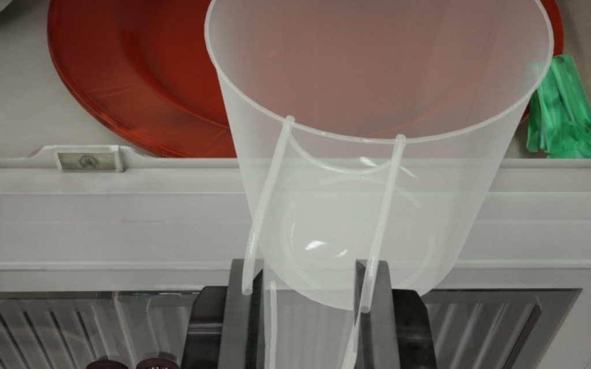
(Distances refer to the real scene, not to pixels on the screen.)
d(the spot at pixel (147, 279), the spot at pixel (205, 183)) - 59 mm
d(the spot at pixel (542, 286), the spot at pixel (19, 3)) - 312 mm
d(the spot at pixel (30, 101), the spot at pixel (100, 80)) - 51 mm
the spot at pixel (205, 183) depth from viewpoint - 249 mm
